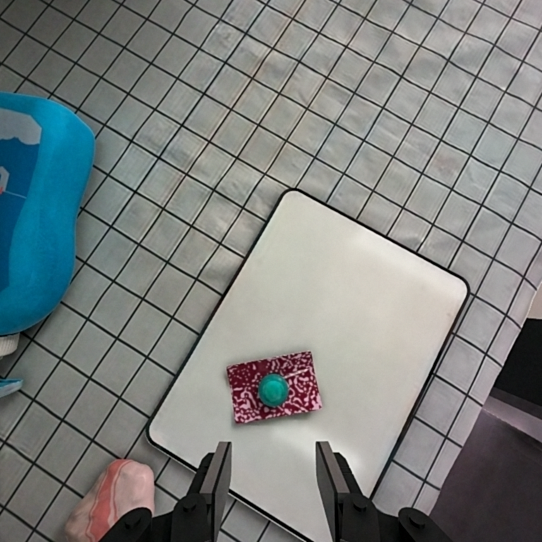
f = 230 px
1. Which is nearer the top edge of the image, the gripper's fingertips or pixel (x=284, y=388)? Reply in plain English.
Pixel (x=284, y=388) is nearer the top of the image than the gripper's fingertips.
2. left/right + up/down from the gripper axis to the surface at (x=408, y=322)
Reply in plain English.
It's 14.1 cm to the right and 6.5 cm up.
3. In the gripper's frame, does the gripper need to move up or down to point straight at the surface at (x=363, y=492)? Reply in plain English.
Shift down.
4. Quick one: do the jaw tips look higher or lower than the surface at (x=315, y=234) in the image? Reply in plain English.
In the image, the jaw tips appear lower than the surface at (x=315, y=234).
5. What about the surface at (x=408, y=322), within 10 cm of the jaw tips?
No
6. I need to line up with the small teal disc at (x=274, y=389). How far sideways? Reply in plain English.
Close to 0.2 cm to the right.
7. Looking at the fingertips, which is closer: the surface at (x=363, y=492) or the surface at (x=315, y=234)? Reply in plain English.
the surface at (x=363, y=492)
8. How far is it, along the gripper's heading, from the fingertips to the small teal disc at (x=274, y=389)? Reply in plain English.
Around 9.2 cm forward.
